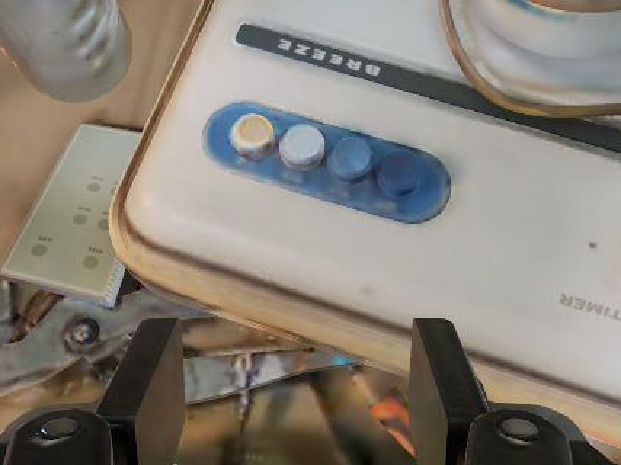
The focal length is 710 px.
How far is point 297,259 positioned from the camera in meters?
0.256

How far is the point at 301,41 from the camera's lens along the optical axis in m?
0.287

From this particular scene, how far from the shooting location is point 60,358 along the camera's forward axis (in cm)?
28.7

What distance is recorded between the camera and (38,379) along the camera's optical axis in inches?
11.28

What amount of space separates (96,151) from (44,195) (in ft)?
0.097

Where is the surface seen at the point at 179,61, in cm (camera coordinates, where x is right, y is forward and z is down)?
(-5.3, 28.8, -7.0)

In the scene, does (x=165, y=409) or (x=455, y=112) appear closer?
(x=165, y=409)

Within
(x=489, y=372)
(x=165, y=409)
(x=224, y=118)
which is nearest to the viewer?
(x=165, y=409)

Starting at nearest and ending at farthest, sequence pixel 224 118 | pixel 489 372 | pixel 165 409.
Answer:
pixel 165 409
pixel 489 372
pixel 224 118

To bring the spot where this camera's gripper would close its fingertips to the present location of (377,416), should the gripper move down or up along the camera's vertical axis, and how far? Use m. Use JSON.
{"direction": "down", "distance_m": 0.048}

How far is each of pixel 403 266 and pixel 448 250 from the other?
0.018 m

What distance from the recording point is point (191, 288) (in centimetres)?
25.7

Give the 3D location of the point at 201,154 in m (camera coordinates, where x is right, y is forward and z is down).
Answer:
(-0.042, 0.270, -0.030)

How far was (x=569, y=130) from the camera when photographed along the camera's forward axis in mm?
274

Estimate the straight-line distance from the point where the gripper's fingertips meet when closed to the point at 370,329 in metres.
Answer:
0.119

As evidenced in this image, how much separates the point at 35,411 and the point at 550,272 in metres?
0.200

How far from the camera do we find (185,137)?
0.273 m

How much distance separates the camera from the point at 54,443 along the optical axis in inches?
3.22

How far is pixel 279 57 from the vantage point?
285 millimetres

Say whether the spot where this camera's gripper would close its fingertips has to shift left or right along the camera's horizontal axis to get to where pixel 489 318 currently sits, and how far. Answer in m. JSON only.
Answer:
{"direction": "right", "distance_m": 0.066}

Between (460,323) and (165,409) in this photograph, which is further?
(460,323)

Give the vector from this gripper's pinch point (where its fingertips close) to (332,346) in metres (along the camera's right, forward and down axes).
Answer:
(0.011, 0.125, 0.017)

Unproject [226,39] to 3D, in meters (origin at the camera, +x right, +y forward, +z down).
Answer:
(-0.034, 0.288, -0.078)

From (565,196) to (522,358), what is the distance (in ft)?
0.211

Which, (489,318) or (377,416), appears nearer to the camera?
(489,318)

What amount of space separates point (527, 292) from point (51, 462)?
20.4cm

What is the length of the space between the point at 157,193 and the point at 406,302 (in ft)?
0.328
